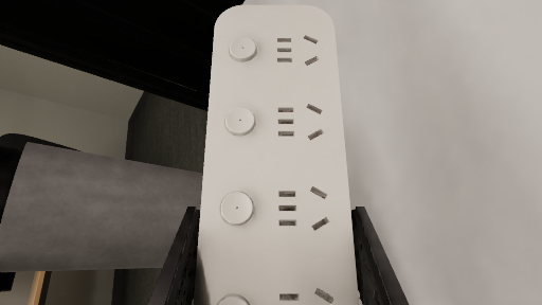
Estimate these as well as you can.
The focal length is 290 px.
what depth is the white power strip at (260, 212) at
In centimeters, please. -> Around 12.8 cm.
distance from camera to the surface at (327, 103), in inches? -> Around 5.7 in.
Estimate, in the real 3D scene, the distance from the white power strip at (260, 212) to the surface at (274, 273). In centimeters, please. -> Around 2.6 cm.
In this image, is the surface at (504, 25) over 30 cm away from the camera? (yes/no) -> No.
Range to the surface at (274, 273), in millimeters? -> Around 120 mm.
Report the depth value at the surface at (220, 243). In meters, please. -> Around 0.124 m.
